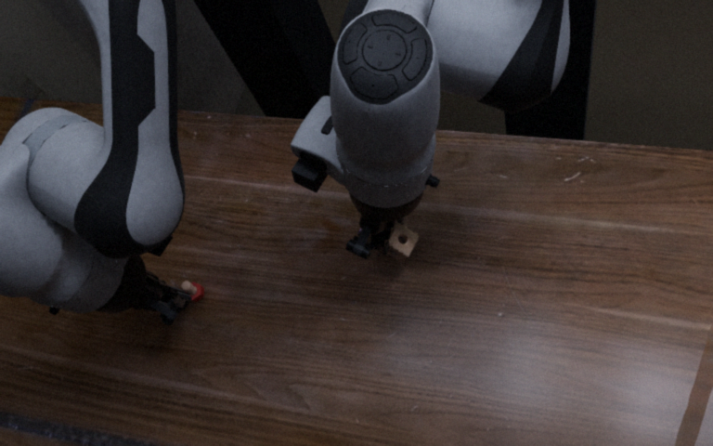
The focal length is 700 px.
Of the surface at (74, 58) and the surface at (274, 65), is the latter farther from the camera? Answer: no
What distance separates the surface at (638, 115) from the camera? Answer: About 184 cm.
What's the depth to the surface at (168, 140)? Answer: I'd estimate 60 cm.
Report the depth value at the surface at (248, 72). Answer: Its depth is about 134 cm.
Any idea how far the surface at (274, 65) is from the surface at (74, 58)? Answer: approx 51 cm
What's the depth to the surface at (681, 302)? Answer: It's roughly 76 cm from the lens.
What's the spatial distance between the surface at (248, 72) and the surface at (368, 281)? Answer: About 64 cm, straight-line.
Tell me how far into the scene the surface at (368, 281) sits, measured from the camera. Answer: I'd say 86 cm.
